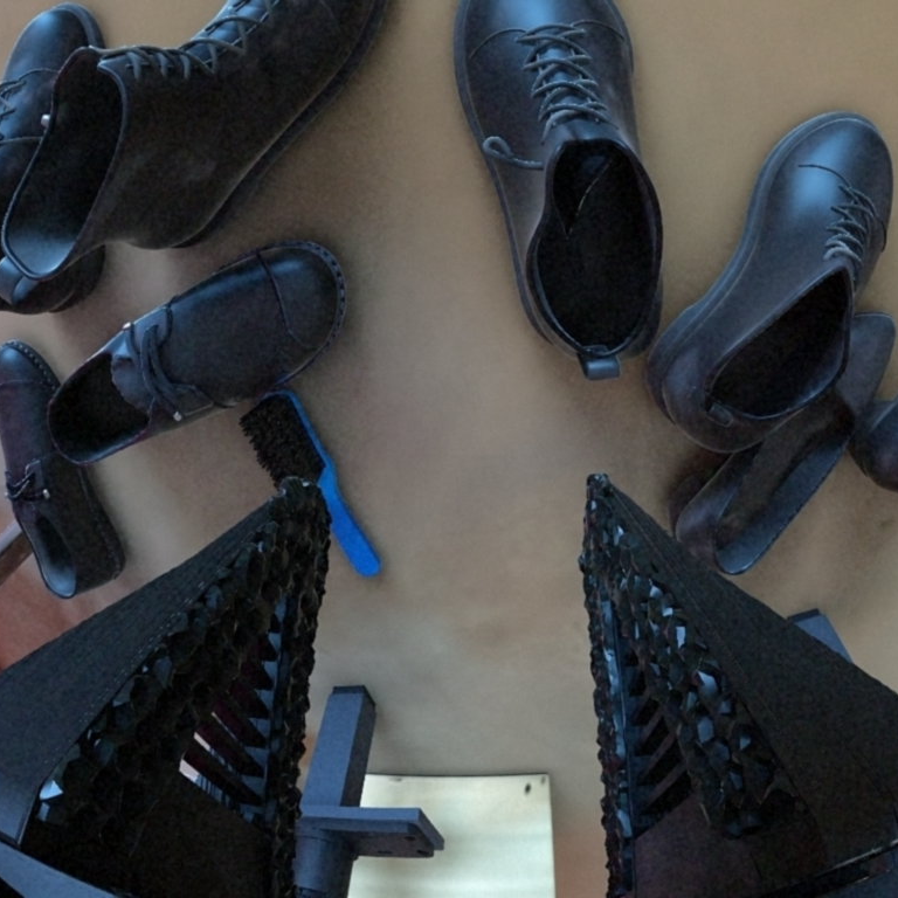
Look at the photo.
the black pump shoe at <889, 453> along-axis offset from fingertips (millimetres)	180
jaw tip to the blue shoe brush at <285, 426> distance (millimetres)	294
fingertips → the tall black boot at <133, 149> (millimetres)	195
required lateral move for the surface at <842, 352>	right
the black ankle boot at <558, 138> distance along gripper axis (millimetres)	162
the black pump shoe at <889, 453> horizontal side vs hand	right
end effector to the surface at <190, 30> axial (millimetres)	309
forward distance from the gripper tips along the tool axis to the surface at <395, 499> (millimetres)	238
